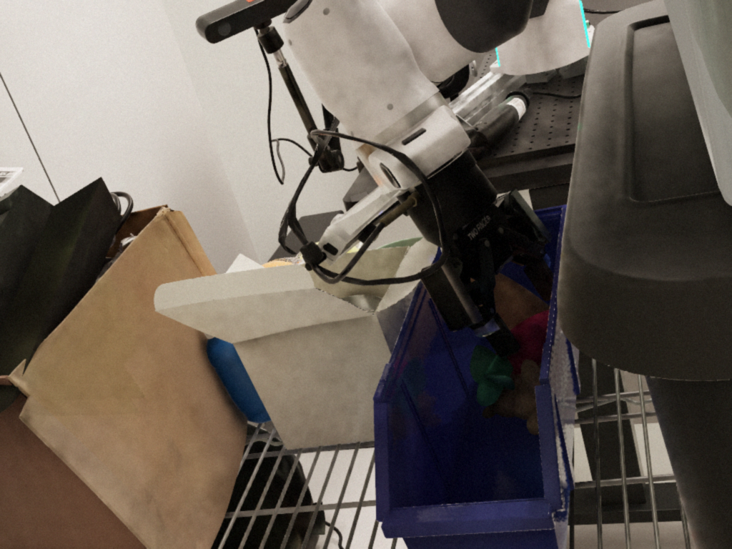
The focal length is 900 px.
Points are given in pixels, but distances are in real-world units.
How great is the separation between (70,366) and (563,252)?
0.473 m

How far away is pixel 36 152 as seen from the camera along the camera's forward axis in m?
1.621

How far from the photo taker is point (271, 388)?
83.7cm

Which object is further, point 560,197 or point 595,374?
point 560,197

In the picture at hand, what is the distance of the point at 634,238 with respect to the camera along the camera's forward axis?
39.9 cm

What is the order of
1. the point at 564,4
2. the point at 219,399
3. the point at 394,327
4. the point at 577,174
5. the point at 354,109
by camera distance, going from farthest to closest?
the point at 564,4, the point at 219,399, the point at 394,327, the point at 354,109, the point at 577,174

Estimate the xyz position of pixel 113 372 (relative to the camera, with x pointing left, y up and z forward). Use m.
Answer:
(0.217, -0.084, 0.776)

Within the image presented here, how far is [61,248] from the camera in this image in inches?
31.18

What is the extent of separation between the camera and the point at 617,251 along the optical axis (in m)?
0.393

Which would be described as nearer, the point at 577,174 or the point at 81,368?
the point at 577,174

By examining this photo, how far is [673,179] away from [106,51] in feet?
5.504

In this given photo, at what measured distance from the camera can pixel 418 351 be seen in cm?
75.1

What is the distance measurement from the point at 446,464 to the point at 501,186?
586mm

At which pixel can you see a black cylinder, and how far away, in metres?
(478, 147), 1.285 metres

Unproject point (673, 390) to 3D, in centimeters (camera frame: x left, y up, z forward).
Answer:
(-14.4, -5.4, 42.2)

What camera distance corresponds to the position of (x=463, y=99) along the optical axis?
144.7 cm

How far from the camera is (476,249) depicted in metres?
0.767

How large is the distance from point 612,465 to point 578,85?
2.100 feet
